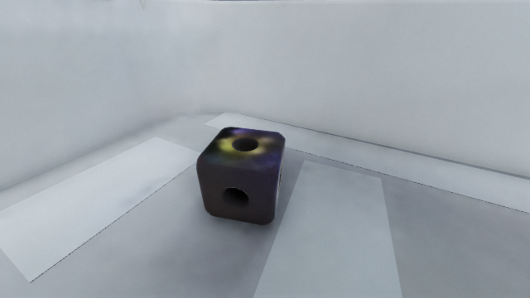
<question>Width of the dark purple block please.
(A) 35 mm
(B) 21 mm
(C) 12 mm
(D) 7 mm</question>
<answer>(A) 35 mm</answer>
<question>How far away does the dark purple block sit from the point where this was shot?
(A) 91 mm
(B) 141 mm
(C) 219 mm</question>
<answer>(A) 91 mm</answer>
